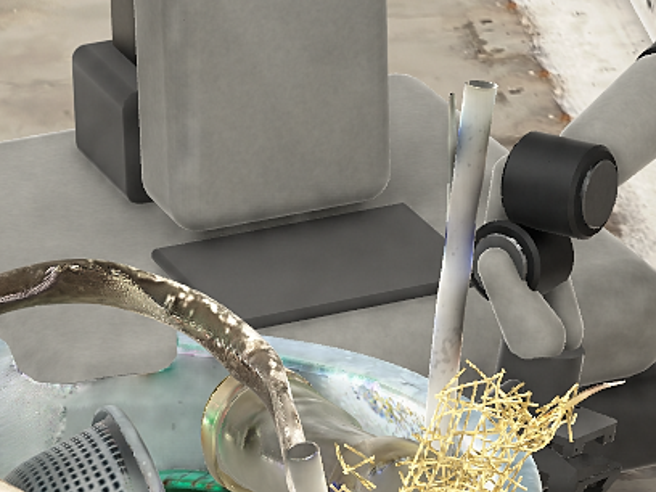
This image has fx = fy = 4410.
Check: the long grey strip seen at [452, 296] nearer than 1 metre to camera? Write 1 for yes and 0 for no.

0

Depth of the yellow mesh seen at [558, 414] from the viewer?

Roughly 2.5 metres

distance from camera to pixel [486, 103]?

Roughly 2.7 metres

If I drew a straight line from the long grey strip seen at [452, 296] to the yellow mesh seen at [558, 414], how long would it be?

Roughly 0.2 metres

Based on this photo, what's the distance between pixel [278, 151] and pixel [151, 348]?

Roughly 0.2 metres

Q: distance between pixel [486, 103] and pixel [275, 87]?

Roughly 0.5 metres

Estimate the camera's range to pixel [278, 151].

Roughly 3.1 metres

